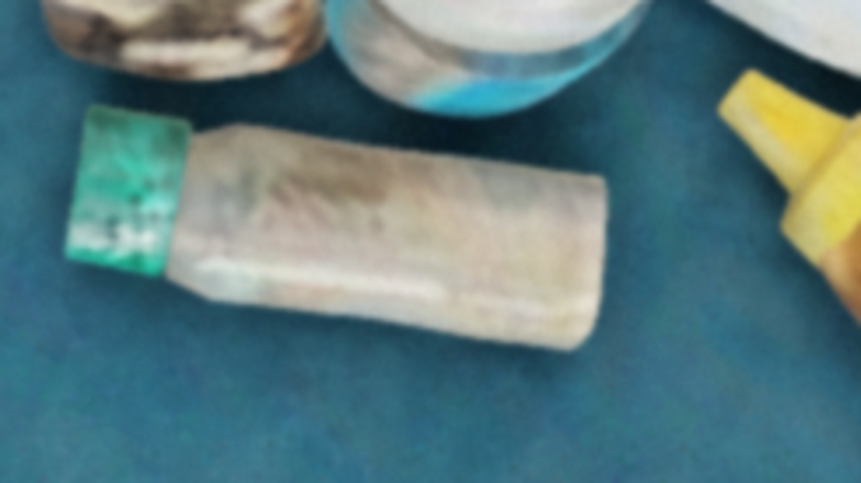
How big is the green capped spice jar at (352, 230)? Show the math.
True span: about 9.0 cm
Edges: (179, 205), (601, 266)
Span in pixels = sqrt((601 - 179)^2 + (266 - 205)^2) = 426 px
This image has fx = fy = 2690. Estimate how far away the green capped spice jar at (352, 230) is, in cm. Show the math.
Distance from the camera = focal length * true span / span in pixels = 2690 * 9.0 / 426 = 56.8 cm
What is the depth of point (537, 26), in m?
0.545
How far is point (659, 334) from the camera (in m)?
0.598
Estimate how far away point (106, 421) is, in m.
0.582
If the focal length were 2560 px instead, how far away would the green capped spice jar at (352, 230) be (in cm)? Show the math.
Distance from the camera = focal length * true span / span in pixels = 2560 * 9.0 / 426 = 54.1 cm
